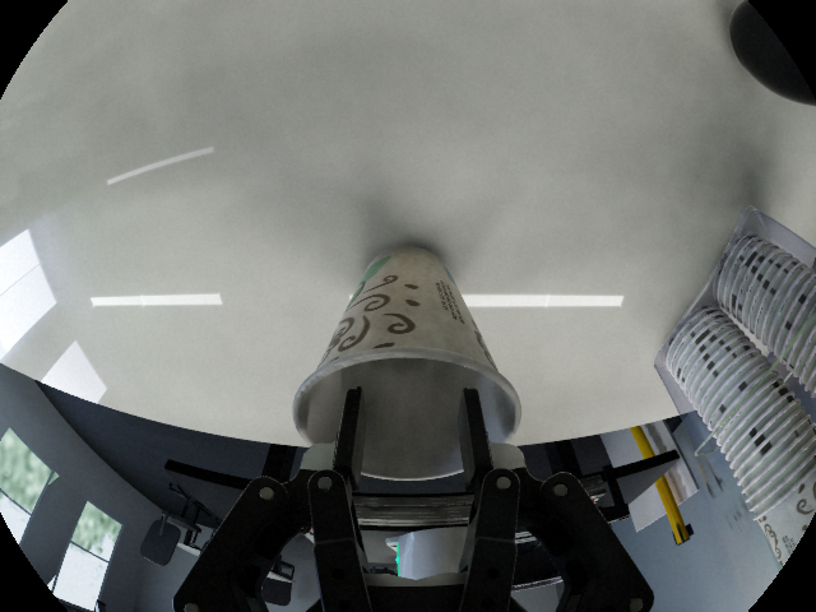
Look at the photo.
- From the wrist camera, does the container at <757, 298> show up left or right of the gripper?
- Right, I think.
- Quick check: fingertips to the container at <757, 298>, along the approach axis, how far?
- Roughly 36 millimeters ahead of the tips.
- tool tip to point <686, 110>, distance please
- 263 millimeters from the fingertips.
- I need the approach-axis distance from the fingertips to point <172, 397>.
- Approximately 96 millimeters.
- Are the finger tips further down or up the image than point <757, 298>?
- The finger tips are further down in the image.
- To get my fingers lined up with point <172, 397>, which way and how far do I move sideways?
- 283 millimeters left, roughly.
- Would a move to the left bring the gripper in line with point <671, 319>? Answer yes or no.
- No.
